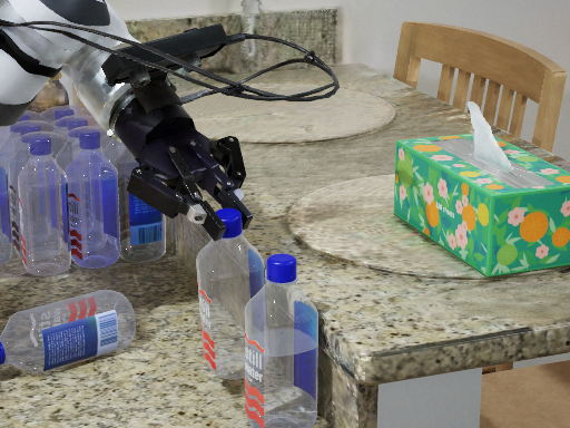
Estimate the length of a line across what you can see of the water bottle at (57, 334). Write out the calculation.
Physical span: about 15.4 cm
Endpoints: (4, 349), (134, 314)
Span in the image = sqrt((134 - 4)^2 + (349 - 314)^2) = 135 px
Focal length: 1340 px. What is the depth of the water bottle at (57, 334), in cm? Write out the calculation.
Depth = focal length * physical span / span in the image = 1340 * 15.4 / 135 = 152.9 cm
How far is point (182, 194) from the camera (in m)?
1.33
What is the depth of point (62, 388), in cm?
142.8
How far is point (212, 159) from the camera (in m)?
1.36
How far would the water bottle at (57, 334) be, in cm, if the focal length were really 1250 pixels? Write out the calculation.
Depth = focal length * physical span / span in the image = 1250 * 15.4 / 135 = 142.6 cm
